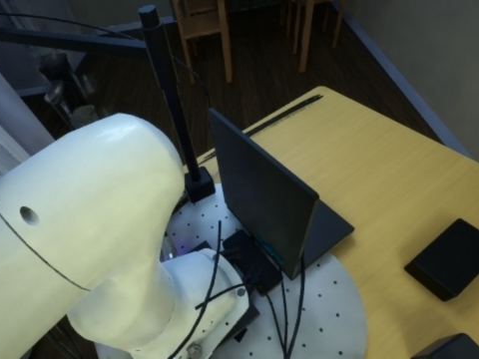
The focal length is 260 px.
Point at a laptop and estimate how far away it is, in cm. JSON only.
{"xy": [243, 161], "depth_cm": 39.2}
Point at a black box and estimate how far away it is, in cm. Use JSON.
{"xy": [438, 261], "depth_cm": 46.1}
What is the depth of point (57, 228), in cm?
16.4
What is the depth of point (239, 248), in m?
0.54
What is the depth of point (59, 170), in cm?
17.5
